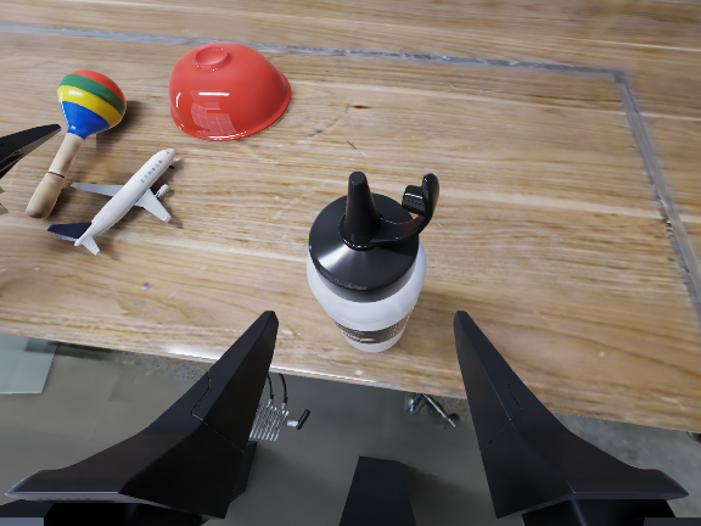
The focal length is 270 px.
The white toy airplane at 146,174 and the colorful maraca at 87,102: distance, in centimetres?
Answer: 12.4
How far back from the lens is the colorful maraca at 87,102, in centimetres?
Answer: 36.6
Tell me which of the red bowl at 236,105 and the white bottle at 377,323 is more distant from the lens.
Answer: red bowl
